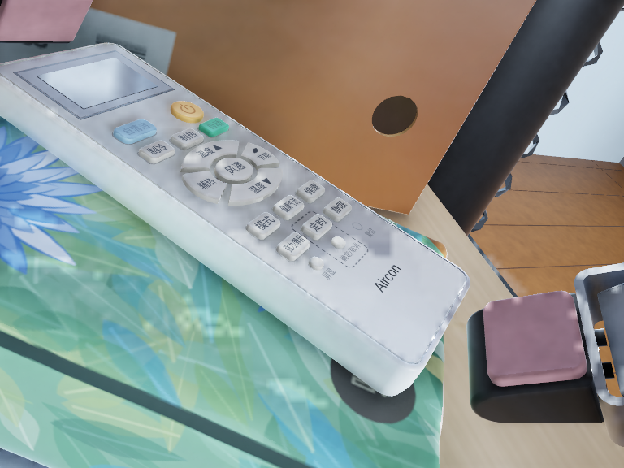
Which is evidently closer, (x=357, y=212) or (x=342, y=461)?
(x=342, y=461)

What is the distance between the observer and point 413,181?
28.7 centimetres

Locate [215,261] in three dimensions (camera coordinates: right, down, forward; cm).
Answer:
(-2.3, 0.6, 14.0)

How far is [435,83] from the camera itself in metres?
0.252

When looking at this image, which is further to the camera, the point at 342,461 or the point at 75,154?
the point at 75,154

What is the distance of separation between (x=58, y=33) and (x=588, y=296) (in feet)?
0.535

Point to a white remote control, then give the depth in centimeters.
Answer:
(75, 108), 15.3 centimeters

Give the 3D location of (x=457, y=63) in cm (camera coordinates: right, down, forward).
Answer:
(6.2, -7.2, 24.8)

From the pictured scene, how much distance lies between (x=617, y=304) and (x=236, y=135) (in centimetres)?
10.9

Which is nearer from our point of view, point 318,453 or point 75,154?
point 318,453

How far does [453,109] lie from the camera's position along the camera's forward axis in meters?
0.263

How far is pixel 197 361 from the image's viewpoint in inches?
4.89

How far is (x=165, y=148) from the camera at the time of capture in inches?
5.97

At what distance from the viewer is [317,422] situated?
0.408 ft

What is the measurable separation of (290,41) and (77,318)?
149 millimetres

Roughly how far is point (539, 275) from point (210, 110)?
5.702 ft

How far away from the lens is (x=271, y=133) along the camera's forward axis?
25.6 centimetres

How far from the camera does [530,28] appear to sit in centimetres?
42.3
